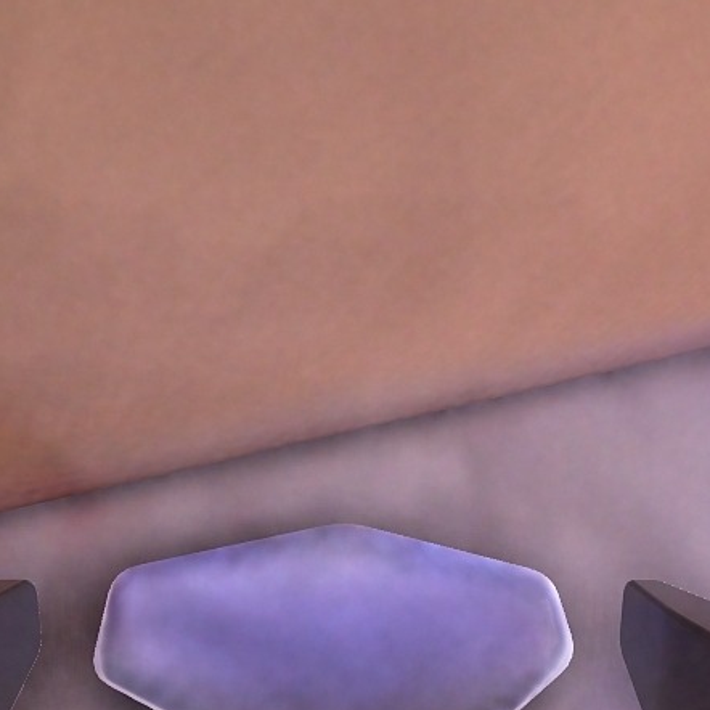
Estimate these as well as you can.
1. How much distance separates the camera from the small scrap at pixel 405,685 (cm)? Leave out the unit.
9.0
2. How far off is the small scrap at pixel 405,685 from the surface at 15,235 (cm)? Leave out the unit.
7.2
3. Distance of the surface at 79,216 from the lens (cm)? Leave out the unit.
7.2
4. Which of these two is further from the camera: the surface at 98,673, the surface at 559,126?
surface at 98,673
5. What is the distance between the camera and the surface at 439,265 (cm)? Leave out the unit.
9.1
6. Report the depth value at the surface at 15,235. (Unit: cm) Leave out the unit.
7.2
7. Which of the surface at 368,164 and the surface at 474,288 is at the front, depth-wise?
surface at 368,164
